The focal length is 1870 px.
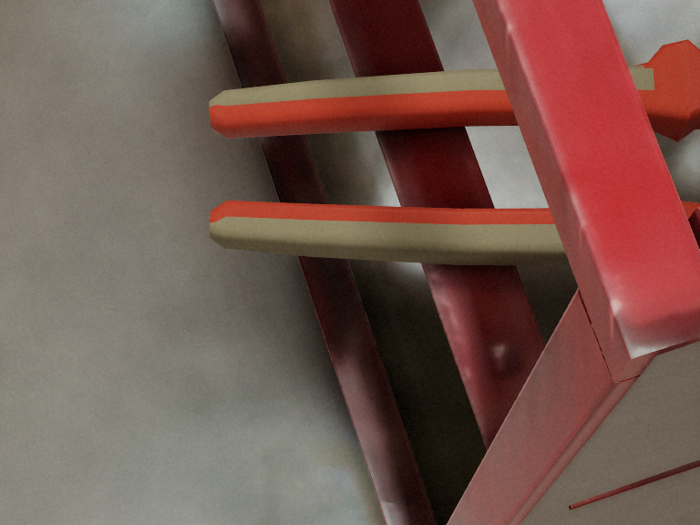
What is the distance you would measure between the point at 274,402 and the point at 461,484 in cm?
10.9

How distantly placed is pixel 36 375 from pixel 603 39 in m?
0.637

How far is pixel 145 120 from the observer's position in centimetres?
104.7

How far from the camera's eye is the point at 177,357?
3.314ft

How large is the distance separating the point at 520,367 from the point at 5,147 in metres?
0.486

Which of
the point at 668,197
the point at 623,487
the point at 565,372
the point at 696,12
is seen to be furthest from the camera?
the point at 696,12

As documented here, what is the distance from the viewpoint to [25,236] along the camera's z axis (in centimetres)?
102.7

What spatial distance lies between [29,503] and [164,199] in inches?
7.15

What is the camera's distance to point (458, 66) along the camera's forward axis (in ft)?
3.477

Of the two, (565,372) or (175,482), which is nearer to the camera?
(565,372)

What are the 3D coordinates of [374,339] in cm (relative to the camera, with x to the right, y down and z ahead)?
(1.3, 4.1, 99.9)

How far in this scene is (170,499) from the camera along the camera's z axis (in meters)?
0.989

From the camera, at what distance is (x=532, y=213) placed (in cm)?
63.3

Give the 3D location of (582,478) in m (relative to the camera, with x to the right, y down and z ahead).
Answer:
(0.071, 0.066, 0.574)

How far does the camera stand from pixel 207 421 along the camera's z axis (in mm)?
1001

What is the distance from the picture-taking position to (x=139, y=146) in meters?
1.042

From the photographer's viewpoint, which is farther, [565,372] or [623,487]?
[623,487]
